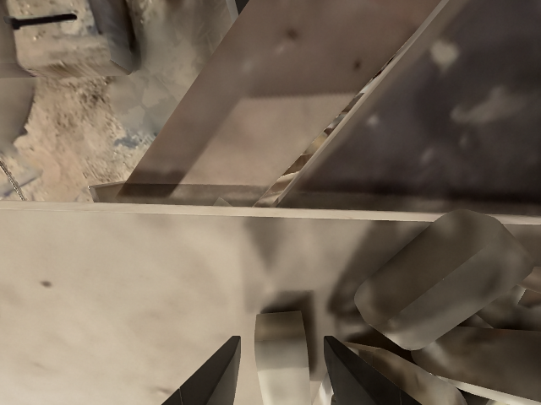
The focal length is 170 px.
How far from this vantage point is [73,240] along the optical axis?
0.083m

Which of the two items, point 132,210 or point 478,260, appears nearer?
point 478,260

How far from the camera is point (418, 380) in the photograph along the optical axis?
82 mm

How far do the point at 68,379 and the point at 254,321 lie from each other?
130mm

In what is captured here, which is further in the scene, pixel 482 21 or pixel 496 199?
pixel 496 199

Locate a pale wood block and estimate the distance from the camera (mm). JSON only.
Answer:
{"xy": [292, 365], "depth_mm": 76}

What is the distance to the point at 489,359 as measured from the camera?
0.228 ft

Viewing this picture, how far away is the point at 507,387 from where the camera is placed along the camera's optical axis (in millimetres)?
63

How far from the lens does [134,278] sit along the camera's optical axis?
89mm

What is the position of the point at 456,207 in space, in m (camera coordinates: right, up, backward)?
(0.098, -0.002, -0.091)

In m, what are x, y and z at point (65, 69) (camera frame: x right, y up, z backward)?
(-0.527, 0.343, -0.445)

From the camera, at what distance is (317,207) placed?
9.2cm

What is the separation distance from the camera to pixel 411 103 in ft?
0.255

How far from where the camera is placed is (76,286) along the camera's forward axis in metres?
0.090

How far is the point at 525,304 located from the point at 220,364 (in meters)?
0.121
